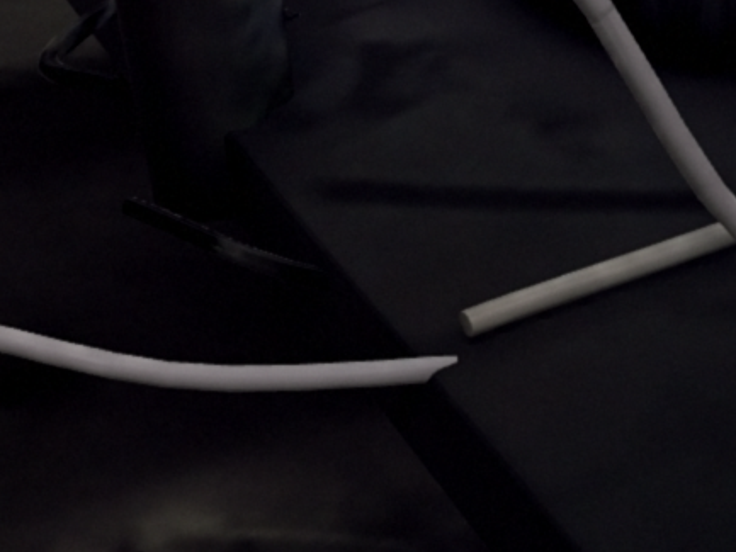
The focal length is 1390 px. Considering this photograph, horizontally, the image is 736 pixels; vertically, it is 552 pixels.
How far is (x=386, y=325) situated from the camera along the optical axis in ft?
0.76

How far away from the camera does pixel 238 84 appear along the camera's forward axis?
10.88 inches

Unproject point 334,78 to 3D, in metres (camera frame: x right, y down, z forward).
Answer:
(-0.007, -0.042, 0.296)

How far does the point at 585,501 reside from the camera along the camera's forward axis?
199mm

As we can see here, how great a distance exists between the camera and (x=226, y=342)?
4.365 feet

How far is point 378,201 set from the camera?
0.851 feet

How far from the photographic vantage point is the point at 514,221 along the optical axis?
0.825ft

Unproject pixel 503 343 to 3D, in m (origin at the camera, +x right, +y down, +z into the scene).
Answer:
(0.021, 0.011, 0.226)

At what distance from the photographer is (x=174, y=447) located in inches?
48.29

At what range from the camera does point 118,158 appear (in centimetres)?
159.1

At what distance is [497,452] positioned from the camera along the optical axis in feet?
0.68

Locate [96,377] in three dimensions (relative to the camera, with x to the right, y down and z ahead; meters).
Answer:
(-0.256, 0.096, 1.302)
